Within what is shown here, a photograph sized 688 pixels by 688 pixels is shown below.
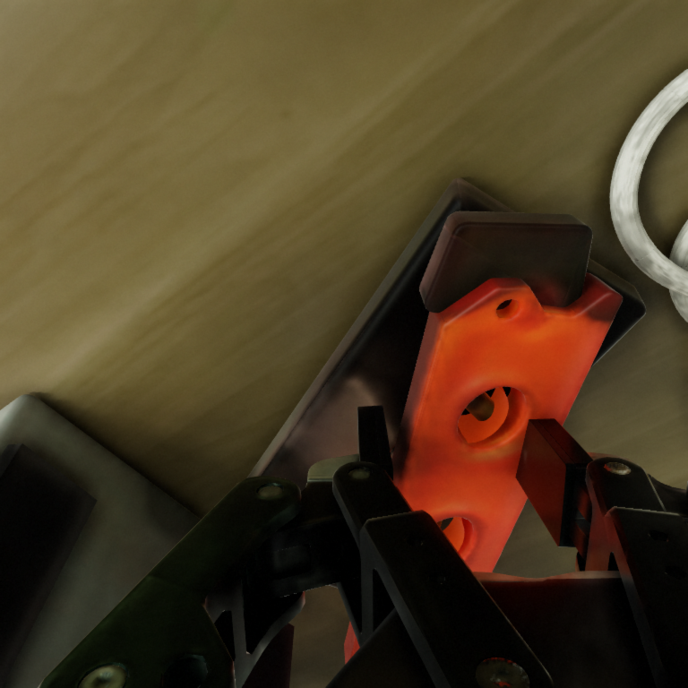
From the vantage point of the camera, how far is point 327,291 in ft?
0.554

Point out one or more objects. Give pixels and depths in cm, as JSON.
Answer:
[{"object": "thin white rope", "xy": [634, 229], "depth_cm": 14.4}]

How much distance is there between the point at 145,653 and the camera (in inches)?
2.97

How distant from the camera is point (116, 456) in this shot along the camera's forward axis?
208 millimetres

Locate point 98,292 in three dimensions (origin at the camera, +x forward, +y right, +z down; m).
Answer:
(0.169, -0.071, -0.015)

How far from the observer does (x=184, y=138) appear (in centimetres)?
14.4

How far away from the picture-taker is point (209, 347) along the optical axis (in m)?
0.180

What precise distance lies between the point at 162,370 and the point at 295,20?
109 millimetres

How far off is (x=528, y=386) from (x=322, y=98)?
0.283ft

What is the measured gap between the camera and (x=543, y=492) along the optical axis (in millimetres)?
143

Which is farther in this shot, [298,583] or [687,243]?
[687,243]

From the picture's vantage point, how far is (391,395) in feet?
0.562

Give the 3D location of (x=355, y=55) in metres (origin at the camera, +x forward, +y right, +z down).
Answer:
(0.133, 0.003, -0.066)

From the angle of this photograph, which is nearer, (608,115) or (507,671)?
(507,671)

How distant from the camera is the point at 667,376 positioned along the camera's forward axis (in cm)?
18.7

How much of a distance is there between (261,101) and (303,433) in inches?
3.76

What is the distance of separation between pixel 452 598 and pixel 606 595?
1.07 inches

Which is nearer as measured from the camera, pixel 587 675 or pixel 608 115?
pixel 587 675
